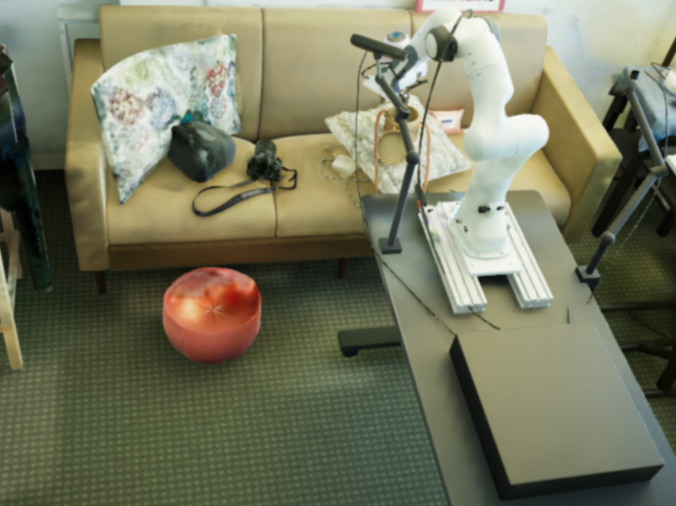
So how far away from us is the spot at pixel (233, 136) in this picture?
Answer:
3.13 metres
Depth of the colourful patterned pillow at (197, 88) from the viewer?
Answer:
2.72 metres
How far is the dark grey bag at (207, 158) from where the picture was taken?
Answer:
2.65 metres
